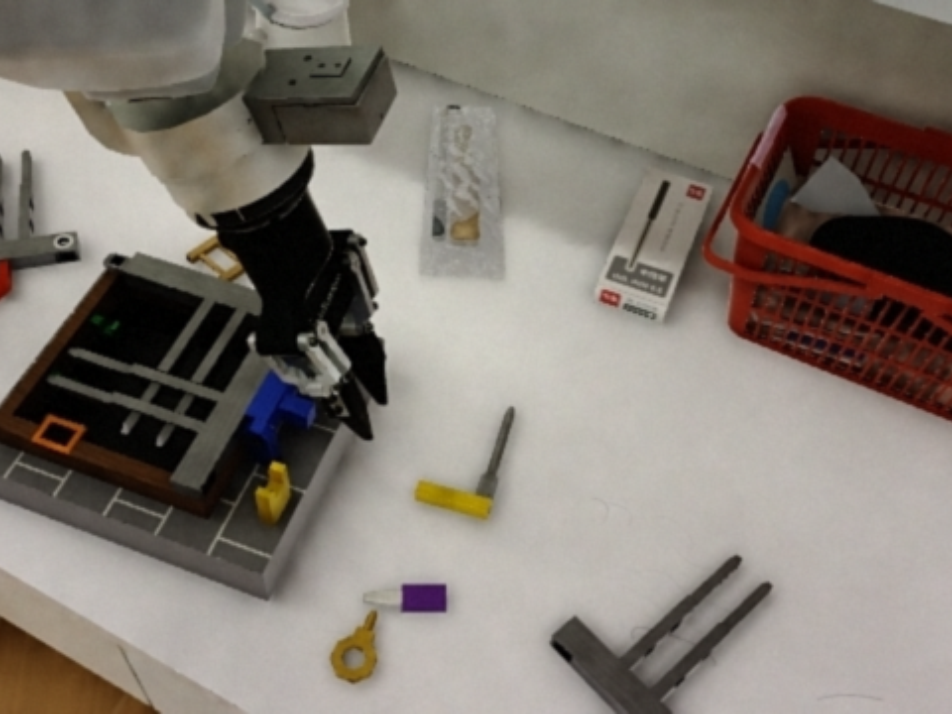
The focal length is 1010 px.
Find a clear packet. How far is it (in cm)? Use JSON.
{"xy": [451, 217], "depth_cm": 81.9}
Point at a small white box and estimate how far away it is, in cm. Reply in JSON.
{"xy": [677, 219], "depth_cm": 81.3}
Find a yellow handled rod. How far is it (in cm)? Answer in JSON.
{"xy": [488, 480], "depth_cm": 67.4}
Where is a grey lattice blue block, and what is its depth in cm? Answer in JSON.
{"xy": [252, 397], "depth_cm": 63.2}
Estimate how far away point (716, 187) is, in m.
0.87
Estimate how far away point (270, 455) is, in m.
0.63
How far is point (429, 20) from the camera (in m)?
0.92
